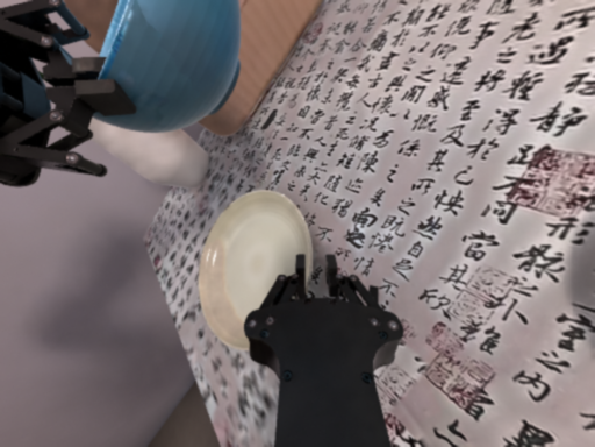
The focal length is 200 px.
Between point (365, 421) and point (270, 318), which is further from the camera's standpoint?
point (270, 318)

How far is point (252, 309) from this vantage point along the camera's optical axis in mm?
270

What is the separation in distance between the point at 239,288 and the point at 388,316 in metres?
0.223

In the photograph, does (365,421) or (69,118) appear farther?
(69,118)

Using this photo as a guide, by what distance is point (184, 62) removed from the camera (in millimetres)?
115

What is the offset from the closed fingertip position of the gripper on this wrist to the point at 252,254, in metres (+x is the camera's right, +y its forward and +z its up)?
(-0.081, 0.115, -0.009)

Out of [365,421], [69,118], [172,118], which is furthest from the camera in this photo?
[172,118]

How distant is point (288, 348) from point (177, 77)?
16.3 cm

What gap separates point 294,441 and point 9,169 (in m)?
0.184

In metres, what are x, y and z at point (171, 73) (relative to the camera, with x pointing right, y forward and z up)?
(-0.071, 0.115, 0.084)

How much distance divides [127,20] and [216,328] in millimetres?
292

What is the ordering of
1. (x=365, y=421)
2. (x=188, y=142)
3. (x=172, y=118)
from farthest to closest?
(x=188, y=142) > (x=172, y=118) > (x=365, y=421)

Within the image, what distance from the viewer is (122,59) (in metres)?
0.102

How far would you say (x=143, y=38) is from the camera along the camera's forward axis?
0.327 feet

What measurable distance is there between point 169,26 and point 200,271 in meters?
0.287

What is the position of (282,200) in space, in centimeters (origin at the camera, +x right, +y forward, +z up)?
(-1.9, 26.6, 3.0)

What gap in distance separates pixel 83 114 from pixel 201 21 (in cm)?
8.2

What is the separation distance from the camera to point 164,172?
374 millimetres

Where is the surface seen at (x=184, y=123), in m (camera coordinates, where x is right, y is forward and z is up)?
(-0.087, 0.157, 0.076)

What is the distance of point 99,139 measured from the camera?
1.045 ft

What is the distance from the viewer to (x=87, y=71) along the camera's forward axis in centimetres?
10.5

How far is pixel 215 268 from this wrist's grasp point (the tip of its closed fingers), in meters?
0.208

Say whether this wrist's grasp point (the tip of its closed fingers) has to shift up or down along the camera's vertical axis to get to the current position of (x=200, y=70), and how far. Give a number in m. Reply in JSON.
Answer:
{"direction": "up", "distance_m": 0.128}

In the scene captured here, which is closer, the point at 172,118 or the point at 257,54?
the point at 172,118

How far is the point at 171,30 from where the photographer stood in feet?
0.339

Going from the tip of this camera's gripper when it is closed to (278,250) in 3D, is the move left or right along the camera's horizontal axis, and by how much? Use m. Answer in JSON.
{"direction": "left", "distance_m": 0.041}

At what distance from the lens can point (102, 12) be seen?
223mm
